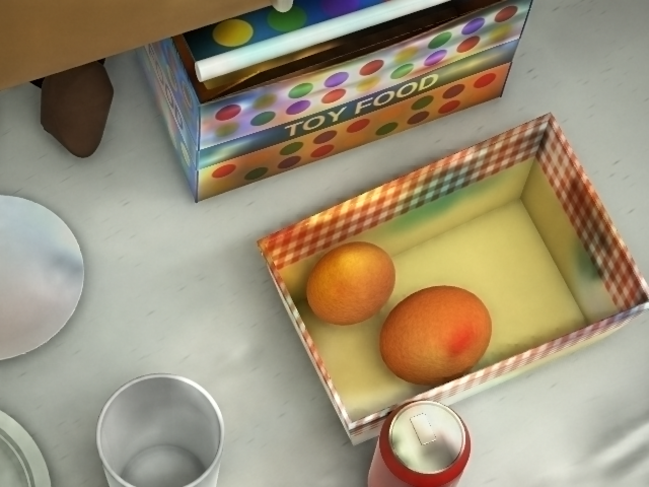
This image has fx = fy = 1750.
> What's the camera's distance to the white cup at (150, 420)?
roughly 1.27 metres
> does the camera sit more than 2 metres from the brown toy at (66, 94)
nope
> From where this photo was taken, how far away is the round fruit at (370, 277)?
roughly 1.32 metres
